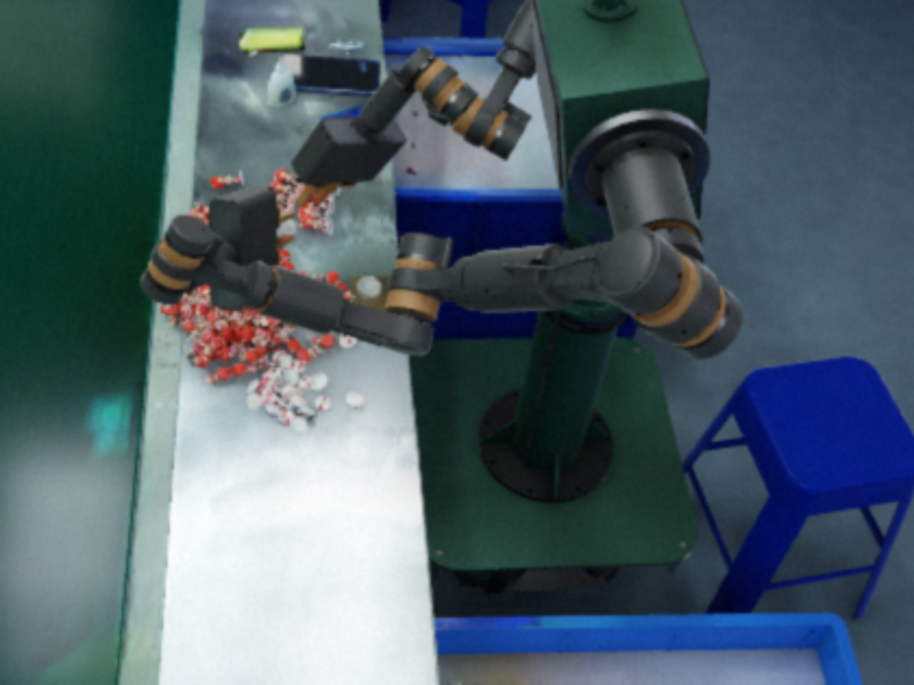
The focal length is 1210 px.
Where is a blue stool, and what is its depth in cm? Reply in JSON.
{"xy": [795, 438], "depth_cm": 204.7}
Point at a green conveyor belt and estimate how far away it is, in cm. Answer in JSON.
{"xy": [57, 57], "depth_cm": 208.5}
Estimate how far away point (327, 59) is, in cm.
212.0
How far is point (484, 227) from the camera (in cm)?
228.0
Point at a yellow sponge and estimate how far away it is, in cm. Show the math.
Position in the image: (264, 44)
Opposite edges: (239, 39), (304, 39)
Span in pixels = 304 − 239 = 65 px
Physical span ≈ 11.4 cm
Distance = focal length × physical span ÷ span in pixels = 1210 × 11.4 ÷ 65 = 212.2 cm
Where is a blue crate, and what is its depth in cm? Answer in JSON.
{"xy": [782, 636], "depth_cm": 169.5}
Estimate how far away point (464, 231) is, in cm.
228.6
